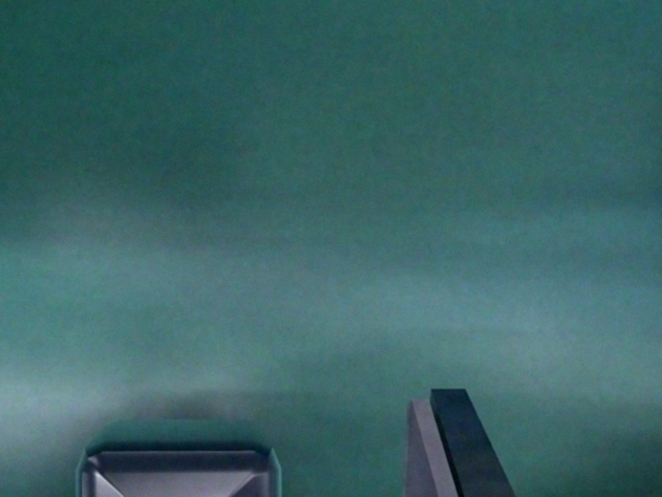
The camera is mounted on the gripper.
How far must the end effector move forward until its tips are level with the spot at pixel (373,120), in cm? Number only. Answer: 9.4
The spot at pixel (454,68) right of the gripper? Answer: yes
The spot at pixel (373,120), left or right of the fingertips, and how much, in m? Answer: right: 0.039
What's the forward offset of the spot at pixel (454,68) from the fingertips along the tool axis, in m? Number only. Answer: 0.099
